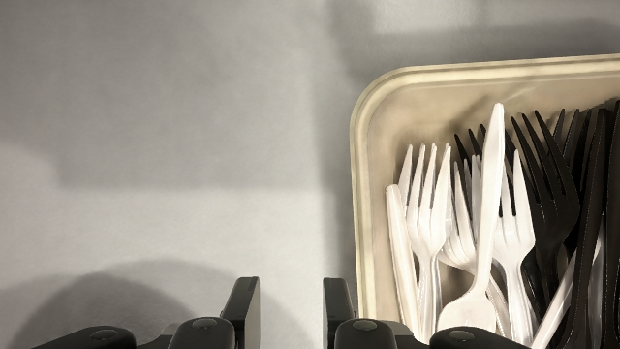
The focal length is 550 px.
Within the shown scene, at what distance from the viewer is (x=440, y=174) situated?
0.820 ft

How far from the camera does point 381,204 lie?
248 mm

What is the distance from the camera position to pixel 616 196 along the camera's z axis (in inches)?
10.04

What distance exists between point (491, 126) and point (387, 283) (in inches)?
3.30

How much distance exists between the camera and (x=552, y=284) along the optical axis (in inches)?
10.55

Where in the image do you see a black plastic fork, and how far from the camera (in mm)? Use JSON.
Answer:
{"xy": [560, 223], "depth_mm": 251}

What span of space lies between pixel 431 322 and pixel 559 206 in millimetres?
81

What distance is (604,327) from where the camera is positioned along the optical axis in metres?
0.261

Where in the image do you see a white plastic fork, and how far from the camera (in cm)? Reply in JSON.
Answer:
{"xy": [460, 248], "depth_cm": 25.7}

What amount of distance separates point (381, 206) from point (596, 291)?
0.122 meters

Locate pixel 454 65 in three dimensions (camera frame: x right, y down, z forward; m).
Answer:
(0.060, -0.045, 0.227)

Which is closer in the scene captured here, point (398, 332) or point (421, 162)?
point (398, 332)

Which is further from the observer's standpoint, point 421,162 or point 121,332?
point 421,162

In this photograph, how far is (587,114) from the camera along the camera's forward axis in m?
0.261

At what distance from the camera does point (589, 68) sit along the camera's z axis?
8.77 inches

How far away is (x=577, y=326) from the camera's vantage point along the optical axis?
25.5cm

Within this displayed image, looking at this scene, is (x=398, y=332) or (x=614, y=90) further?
(x=614, y=90)

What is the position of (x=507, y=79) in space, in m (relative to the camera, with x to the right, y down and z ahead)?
(0.081, -0.039, 0.226)

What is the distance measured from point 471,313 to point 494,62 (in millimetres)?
126

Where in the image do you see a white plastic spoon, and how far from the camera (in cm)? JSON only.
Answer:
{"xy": [453, 313], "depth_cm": 27.4}
